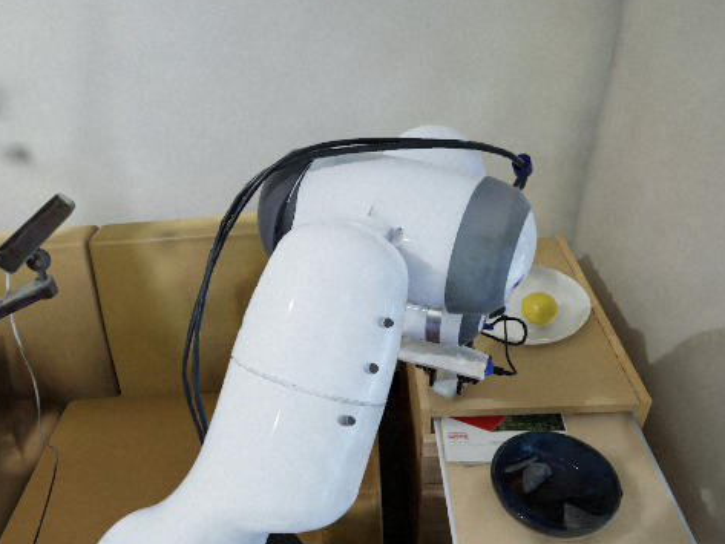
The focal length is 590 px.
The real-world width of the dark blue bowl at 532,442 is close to 7 inches.
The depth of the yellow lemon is 46 inches.
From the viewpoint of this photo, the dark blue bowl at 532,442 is 39 inches away.
